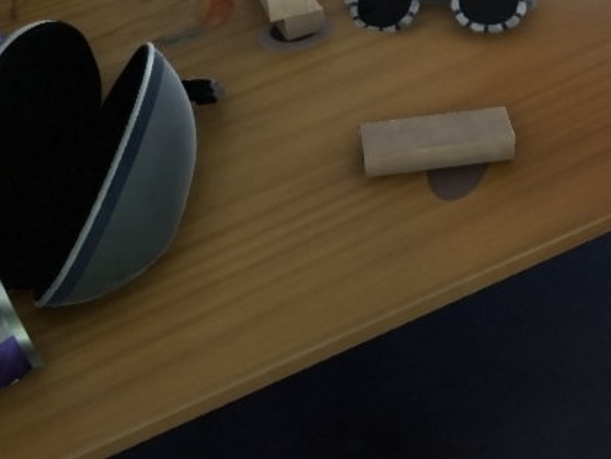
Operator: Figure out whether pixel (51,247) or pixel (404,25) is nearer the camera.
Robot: pixel (51,247)
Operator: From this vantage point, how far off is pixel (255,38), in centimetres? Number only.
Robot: 57.2
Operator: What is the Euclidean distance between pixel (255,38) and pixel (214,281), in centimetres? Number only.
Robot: 19.5
